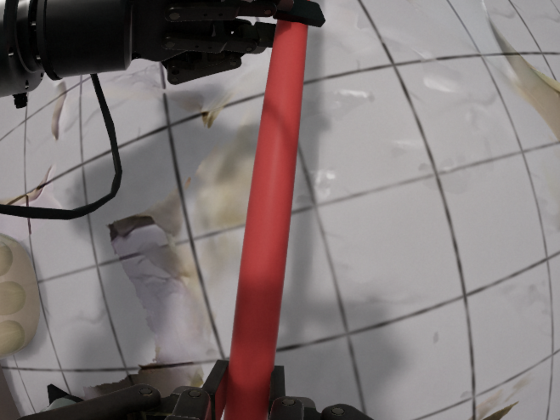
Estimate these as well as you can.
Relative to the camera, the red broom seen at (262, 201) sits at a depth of 15 cm.
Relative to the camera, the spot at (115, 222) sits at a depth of 36 cm.
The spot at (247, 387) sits 12 cm from the camera.
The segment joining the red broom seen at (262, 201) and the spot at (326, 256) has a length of 20 cm.
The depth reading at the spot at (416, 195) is 32 cm.
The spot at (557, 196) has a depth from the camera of 30 cm.
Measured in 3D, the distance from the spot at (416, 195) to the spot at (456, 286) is 12 cm.
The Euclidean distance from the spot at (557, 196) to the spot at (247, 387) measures 46 cm.
